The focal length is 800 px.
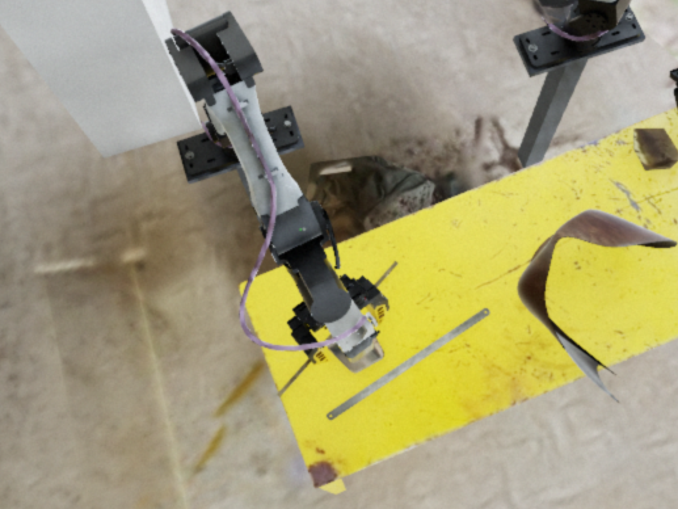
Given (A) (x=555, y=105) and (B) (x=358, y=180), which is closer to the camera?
(A) (x=555, y=105)

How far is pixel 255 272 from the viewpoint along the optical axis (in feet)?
3.446

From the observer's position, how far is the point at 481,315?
1.268 meters

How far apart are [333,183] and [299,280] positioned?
811 mm

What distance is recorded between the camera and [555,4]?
1.933 meters

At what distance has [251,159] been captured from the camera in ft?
3.262

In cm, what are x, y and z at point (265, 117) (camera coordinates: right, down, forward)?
(-12.7, -23.7, 138.4)

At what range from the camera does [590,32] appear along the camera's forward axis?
131.9 cm

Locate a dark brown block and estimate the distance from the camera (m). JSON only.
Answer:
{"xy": [649, 150], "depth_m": 1.308}

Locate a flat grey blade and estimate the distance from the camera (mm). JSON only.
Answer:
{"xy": [357, 398], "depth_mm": 1238}

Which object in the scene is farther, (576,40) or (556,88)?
(556,88)

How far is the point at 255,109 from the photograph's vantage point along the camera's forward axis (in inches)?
38.20

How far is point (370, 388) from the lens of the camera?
1.241 m

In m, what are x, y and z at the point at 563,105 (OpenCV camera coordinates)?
(0.447, -0.297, 1.612)

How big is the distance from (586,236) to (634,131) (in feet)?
0.967

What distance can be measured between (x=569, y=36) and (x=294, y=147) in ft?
1.650

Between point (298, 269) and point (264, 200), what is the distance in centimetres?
10.4

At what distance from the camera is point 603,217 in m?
1.193

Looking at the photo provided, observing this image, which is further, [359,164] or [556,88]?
[359,164]
